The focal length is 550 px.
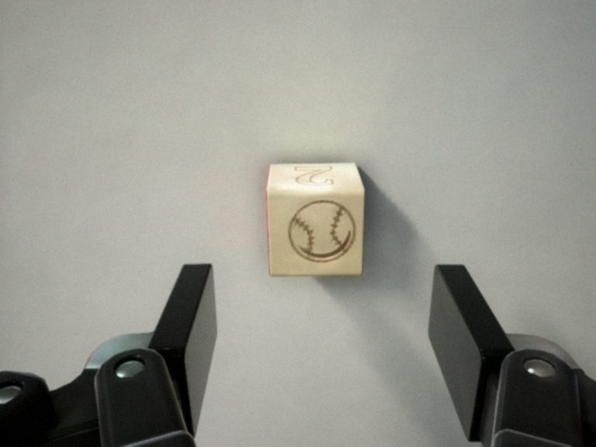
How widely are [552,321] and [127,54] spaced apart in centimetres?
18.8

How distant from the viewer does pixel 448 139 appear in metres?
0.193

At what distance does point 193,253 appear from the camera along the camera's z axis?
0.209 m

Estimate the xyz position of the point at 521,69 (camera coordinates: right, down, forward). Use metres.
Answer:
(0.074, -0.051, 0.184)

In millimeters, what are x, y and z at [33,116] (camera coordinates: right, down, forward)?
(-90, -36, 189)

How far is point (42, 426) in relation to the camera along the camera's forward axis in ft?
0.288

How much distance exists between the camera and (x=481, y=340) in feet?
0.344

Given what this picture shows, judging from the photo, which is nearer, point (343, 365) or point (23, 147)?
point (23, 147)

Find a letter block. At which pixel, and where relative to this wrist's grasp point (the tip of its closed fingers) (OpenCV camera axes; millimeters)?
(324, 209), offset (2, -22, 27)

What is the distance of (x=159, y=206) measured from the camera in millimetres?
202

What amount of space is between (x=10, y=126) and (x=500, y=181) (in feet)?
0.568

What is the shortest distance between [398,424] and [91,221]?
0.154 m

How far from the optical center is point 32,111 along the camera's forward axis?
18.8cm

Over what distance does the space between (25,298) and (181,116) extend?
98 millimetres

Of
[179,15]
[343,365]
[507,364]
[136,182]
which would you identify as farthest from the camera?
[343,365]

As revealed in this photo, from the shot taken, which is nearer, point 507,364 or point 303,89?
point 507,364

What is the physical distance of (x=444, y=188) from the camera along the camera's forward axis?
20.0 cm

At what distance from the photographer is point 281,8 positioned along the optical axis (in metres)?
0.176
